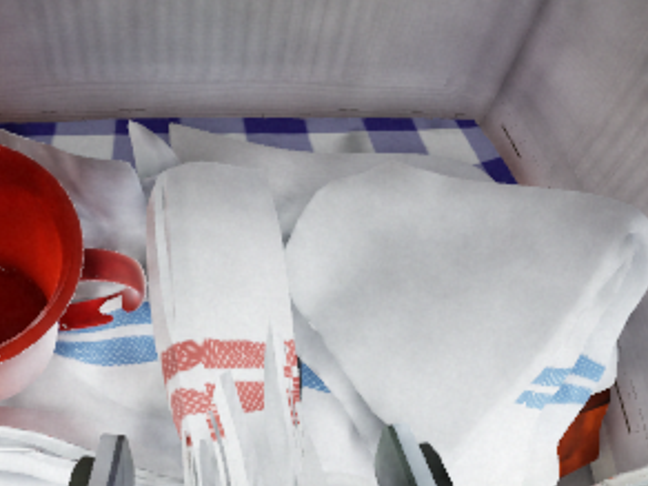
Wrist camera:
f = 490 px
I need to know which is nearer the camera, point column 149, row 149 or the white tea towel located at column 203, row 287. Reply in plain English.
It looks like the white tea towel located at column 203, row 287 is nearer.

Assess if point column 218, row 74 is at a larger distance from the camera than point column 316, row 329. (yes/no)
Yes.

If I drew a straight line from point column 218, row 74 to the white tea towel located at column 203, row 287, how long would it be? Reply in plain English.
Around 7.2 inches, point to point.

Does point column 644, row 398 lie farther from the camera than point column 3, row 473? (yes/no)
Yes.

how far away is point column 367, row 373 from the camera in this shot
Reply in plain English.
6.9 inches, roughly.

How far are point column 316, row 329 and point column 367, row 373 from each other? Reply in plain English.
That's roughly 1.4 inches.

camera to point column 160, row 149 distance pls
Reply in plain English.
The camera is 8.0 inches from point column 160, row 149.

